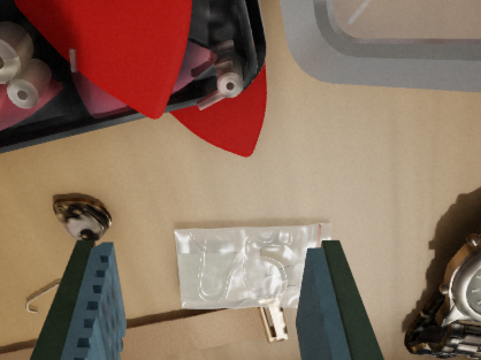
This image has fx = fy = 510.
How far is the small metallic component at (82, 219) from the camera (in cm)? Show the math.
Actual span: about 2.0 cm
Endpoints: (58, 219), (111, 219)
Span in pixels = 111 - 58 = 53 px
Depth = focal length * actual span / span in pixels = 510 * 2.0 / 53 = 19.2 cm
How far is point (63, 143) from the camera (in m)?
0.173
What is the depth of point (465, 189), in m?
0.184
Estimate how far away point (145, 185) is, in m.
0.184
